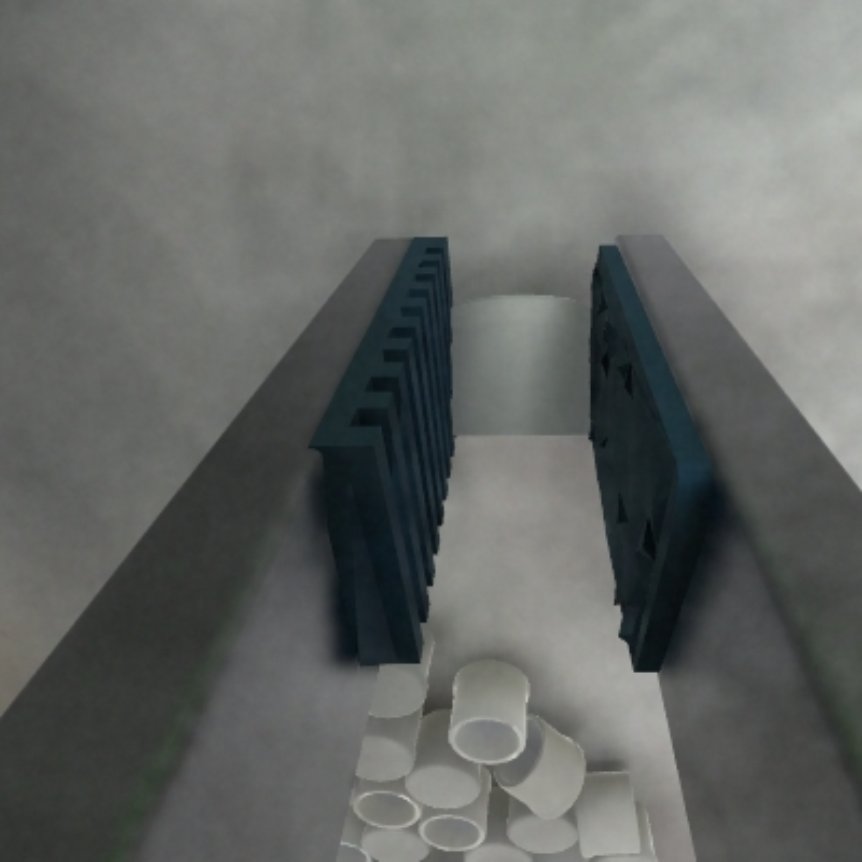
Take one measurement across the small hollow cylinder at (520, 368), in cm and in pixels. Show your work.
Actual span ≈ 1.6 cm
Opposite edges: (520, 295), (520, 435)
Apparent span = 435 - 295 = 140 px
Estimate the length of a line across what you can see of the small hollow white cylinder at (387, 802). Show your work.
Actual span ≈ 1.9 cm
Opposite edges: (353, 805), (419, 801)
Apparent span = √((419 - 353)² + (805 - 801)²) = 66 px
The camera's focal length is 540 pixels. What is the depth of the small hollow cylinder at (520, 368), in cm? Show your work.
Depth = focal length × actual span / apparent span = 540 × 1.6 / 140 = 6.2 cm
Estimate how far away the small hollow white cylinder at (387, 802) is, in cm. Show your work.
Depth = focal length × actual span / apparent span = 540 × 1.9 / 66 = 15.5 cm
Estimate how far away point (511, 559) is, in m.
0.129
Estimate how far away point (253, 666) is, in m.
0.024
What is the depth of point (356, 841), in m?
0.162
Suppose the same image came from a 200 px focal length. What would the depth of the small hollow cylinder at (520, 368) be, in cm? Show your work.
Depth = focal length × actual span / apparent span = 200 × 1.6 / 140 = 2.3 cm
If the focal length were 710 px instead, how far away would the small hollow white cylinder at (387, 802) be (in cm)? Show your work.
Depth = focal length × actual span / apparent span = 710 × 1.9 / 66 = 20.4 cm
